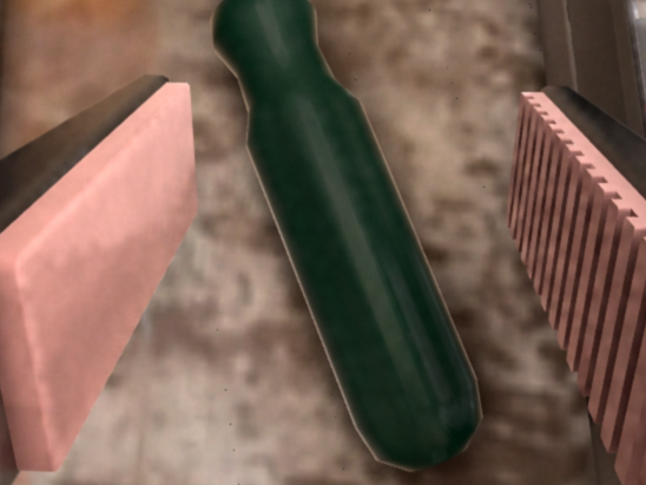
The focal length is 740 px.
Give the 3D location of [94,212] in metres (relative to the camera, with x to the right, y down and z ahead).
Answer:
(-0.020, -0.003, 0.067)

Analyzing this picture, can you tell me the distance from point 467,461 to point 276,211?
55 millimetres

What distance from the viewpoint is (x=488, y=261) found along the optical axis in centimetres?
13.4

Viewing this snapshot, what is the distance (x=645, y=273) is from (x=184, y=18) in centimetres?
11.1

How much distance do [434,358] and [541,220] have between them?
0.032m

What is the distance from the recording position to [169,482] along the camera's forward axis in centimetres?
12.9

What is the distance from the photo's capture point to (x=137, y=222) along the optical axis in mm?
80

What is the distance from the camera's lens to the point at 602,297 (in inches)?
2.58

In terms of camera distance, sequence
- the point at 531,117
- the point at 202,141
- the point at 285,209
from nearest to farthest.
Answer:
1. the point at 531,117
2. the point at 285,209
3. the point at 202,141

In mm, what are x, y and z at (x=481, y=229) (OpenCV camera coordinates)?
(29, -2, 135)

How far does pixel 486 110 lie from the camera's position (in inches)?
5.44

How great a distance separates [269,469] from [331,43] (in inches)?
3.11

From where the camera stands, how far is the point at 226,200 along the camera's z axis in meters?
0.137

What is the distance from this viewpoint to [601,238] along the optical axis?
6.8 cm

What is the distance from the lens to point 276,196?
0.119m

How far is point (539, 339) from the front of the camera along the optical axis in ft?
0.430

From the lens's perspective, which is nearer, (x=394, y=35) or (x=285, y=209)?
(x=285, y=209)

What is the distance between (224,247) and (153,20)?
4.6 cm

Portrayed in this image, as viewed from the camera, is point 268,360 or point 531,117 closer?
point 531,117

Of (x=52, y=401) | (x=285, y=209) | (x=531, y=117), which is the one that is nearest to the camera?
(x=52, y=401)

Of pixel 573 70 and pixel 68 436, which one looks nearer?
pixel 68 436

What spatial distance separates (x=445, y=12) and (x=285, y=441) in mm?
85

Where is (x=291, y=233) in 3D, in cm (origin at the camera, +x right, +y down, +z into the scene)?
(-0.5, -0.1, 11.8)
